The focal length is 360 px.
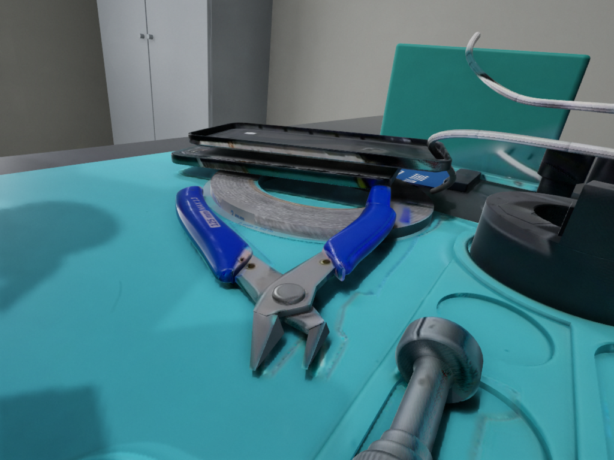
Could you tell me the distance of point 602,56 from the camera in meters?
1.301

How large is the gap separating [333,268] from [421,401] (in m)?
0.056

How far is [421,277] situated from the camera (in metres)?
0.141

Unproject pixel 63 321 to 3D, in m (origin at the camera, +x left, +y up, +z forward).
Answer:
(0.068, -0.026, 0.099)

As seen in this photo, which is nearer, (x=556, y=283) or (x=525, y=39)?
(x=556, y=283)

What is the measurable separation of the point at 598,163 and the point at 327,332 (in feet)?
0.665

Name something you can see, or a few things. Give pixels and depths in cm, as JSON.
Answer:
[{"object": "blue handled cutters", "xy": [291, 287], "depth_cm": 10.7}, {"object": "white cord", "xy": [590, 150], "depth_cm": 14.0}, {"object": "phone back cover", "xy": [385, 147], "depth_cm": 23.4}, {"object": "grey screwdriver", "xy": [430, 358], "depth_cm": 8.1}]

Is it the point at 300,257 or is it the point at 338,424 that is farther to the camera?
the point at 300,257

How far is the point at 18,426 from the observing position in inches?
2.80

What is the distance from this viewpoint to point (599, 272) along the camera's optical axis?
0.115 metres

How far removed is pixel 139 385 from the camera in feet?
0.271

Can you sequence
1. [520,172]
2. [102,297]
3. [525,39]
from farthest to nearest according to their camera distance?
1. [525,39]
2. [520,172]
3. [102,297]

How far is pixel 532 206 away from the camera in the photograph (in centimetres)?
15.5

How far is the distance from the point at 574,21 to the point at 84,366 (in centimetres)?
180.5

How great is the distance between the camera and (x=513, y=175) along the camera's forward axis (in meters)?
0.314

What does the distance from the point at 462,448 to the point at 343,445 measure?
0.087 feet

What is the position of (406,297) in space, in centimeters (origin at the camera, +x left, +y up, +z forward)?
(-3.6, -2.4, 12.8)

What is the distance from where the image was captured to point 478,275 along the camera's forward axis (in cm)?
14.1
